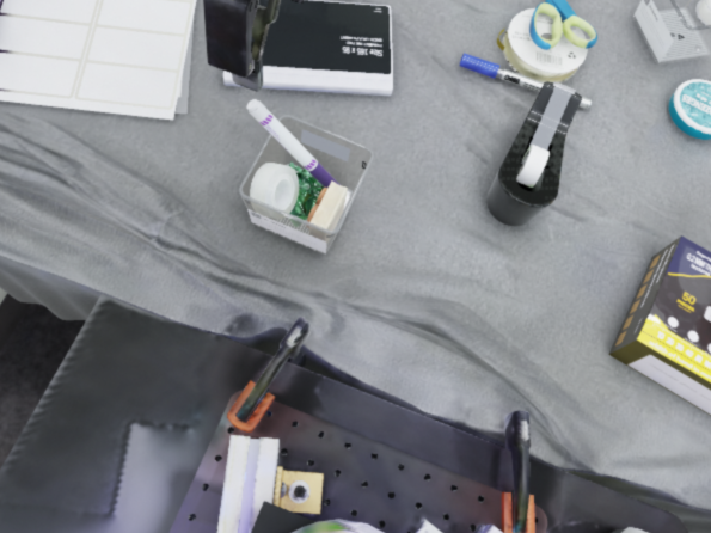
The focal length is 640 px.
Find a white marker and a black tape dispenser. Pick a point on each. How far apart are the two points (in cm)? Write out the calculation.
White marker: at (268, 120), depth: about 59.1 cm
Black tape dispenser: at (504, 197), depth: about 64.1 cm
Gap across the image: about 23.9 cm
Depth gap = 64.1 - 59.1 = 5.0 cm
Total distance = sqrt(gap across the image^2 + depth gap^2) = sqrt(23.9^2 + 5.0^2) = 24.4 cm
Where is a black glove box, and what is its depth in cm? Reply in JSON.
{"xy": [668, 295], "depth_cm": 61.7}
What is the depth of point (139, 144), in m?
0.680
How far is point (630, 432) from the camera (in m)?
0.621
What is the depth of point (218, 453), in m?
0.559
